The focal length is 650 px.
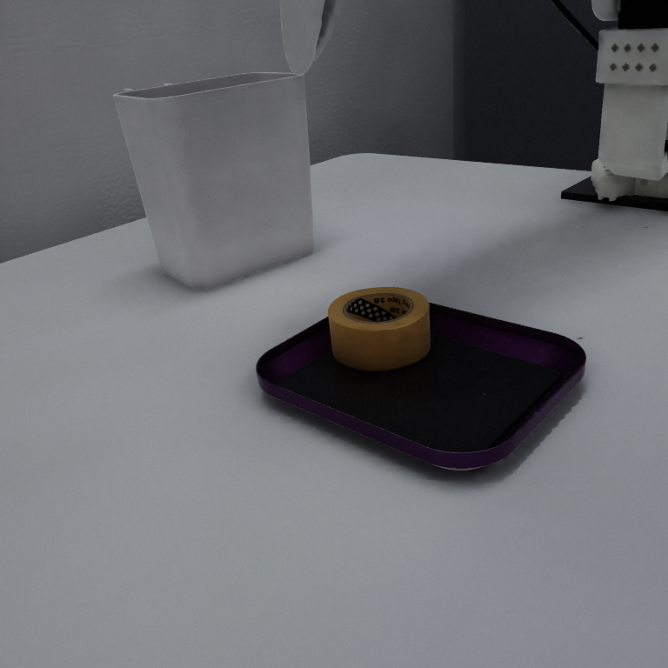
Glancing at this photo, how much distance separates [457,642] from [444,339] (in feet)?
0.472

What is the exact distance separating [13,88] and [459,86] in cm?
59.4

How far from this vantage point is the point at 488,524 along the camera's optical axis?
18.2 centimetres

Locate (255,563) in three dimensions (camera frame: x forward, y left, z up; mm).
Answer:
(177, 21, -62)

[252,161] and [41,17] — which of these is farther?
[41,17]

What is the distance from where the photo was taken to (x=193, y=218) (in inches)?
13.40

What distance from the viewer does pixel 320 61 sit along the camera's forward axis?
0.690 metres

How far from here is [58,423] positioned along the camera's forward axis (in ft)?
0.822

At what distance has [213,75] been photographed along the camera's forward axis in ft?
1.967

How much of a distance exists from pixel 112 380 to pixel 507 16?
711mm

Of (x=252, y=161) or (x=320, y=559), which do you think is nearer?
(x=320, y=559)

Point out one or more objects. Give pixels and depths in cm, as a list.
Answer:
- white container (210,159): 33.4 cm
- shallow rectangular container (435,421): 22.3 cm
- yellow tape (378,320): 28.3 cm

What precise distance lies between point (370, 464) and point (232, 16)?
0.523 meters

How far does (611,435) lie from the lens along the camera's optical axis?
0.212 m

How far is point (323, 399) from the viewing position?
0.242 metres

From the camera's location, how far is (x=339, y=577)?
0.557 ft

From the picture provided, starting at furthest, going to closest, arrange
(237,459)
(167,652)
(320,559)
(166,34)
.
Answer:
(166,34) → (237,459) → (320,559) → (167,652)

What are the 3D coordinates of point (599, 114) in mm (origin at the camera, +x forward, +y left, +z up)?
(752, -306, 253)
